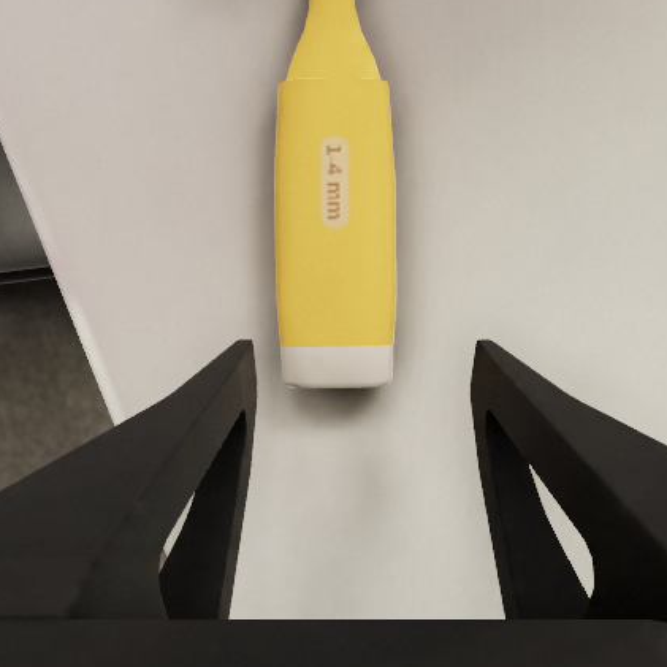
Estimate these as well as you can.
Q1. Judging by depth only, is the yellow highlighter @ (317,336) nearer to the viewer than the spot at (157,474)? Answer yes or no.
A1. no

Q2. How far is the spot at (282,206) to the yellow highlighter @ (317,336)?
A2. The distance separating the spot at (282,206) and the yellow highlighter @ (317,336) is roughly 3.0 centimetres.

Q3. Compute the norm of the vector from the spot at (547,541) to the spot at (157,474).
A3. The distance separating the spot at (547,541) and the spot at (157,474) is roughly 6.9 centimetres.

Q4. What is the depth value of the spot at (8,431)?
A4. The z-distance from the camera to the spot at (8,431) is 87.1 centimetres.

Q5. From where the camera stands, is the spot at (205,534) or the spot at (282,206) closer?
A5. Checking the spot at (205,534) against the spot at (282,206), the one with less depth is the spot at (205,534).

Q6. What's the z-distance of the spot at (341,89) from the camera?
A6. The spot at (341,89) appears at a camera distance of 14.0 centimetres.

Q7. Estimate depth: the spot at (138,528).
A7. Seen from the camera, the spot at (138,528) lies at a depth of 6.8 centimetres.

